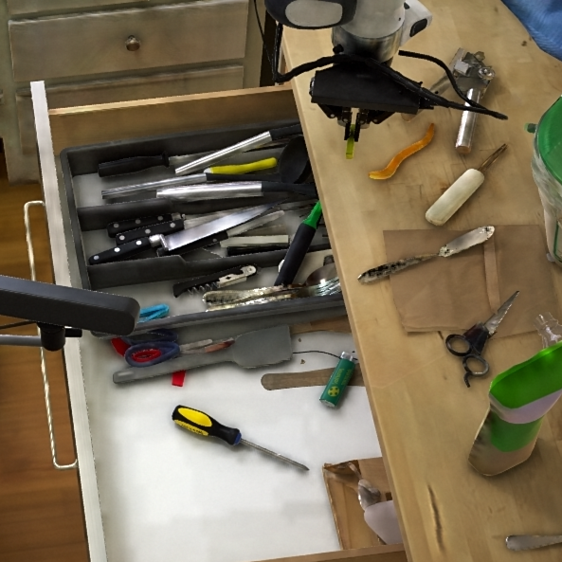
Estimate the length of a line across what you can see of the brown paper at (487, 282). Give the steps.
Physical size ≈ 21.6 cm
Opposite edges: (394, 303), (550, 269)
Size in pixels = √((550 − 394)² + (303 − 269)²) = 160 px
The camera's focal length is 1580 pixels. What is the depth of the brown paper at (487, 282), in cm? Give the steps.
Distance from the camera = focal length × physical size ÷ size in pixels = 1580 × 21.6 ÷ 160 = 213.3 cm
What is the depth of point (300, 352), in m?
2.243
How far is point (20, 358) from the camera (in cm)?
308.4
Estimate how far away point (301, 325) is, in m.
2.260
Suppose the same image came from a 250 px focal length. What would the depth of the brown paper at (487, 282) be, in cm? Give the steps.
Distance from the camera = focal length × physical size ÷ size in pixels = 250 × 21.6 ÷ 160 = 33.8 cm
